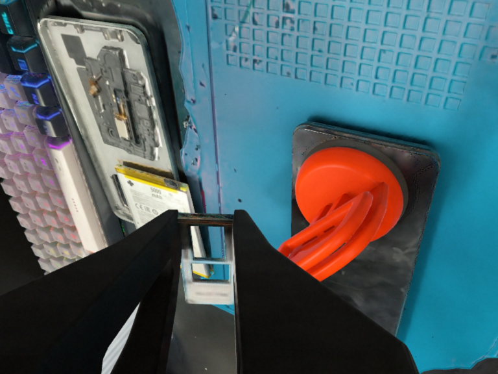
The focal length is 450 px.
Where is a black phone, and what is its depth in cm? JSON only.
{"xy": [414, 147], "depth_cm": 21.3}
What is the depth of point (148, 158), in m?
0.316
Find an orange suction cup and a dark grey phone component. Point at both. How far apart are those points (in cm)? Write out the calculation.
Orange suction cup: pixel (349, 196), depth: about 22.1 cm
Dark grey phone component: pixel (116, 89), depth: about 28.3 cm
Offset across the image: about 14.8 cm
Depth offset = 28.3 - 22.1 = 6.2 cm
Straight-line distance = sqrt(offset across the image^2 + depth offset^2) = sqrt(14.8^2 + 6.2^2) = 16.0 cm
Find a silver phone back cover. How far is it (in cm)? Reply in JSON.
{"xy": [78, 37], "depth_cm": 27.5}
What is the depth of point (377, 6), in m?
0.195
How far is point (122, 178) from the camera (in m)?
0.335
